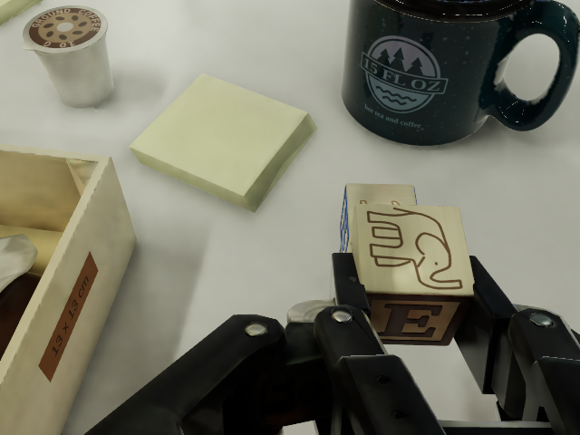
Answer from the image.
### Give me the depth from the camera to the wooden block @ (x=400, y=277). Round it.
approx. 15 cm

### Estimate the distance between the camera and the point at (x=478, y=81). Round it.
approx. 31 cm

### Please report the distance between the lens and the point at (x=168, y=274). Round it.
approx. 29 cm

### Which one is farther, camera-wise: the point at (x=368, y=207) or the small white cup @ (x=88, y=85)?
the small white cup @ (x=88, y=85)

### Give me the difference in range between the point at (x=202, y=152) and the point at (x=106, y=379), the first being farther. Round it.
approx. 7 cm

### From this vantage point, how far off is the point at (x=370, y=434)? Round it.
approx. 8 cm

